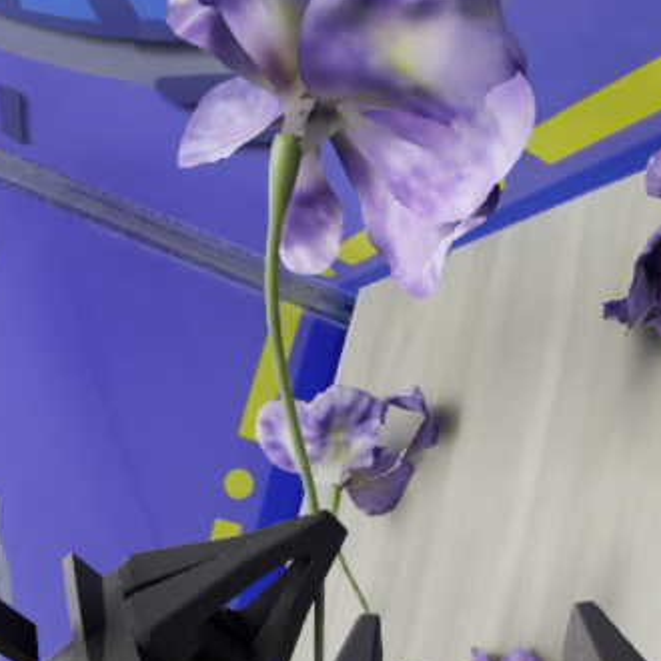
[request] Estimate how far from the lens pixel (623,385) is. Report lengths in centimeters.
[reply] The depth is 34.5 cm.
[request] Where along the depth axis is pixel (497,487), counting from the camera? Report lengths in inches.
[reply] The depth is 16.5 in.
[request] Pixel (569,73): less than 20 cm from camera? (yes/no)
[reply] No.
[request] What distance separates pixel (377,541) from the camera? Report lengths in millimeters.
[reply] 540 mm from the camera.
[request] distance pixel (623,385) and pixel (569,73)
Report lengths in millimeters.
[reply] It's about 178 mm.
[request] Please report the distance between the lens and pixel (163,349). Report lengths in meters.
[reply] Roughly 0.749 m.
